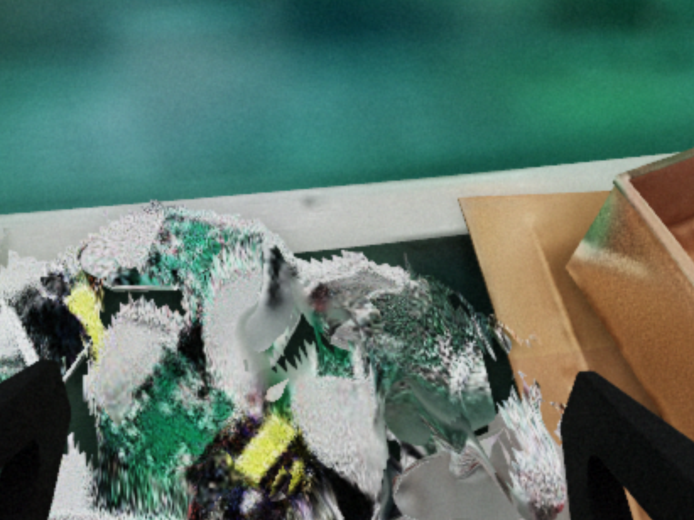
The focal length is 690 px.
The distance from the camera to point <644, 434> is 8.7 cm.
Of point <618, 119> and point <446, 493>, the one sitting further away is point <618, 119>.
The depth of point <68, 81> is 40.7 cm.
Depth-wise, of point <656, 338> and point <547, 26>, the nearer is point <656, 338>.
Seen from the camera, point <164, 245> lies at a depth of 32.6 cm.
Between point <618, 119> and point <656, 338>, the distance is 18.9 cm.
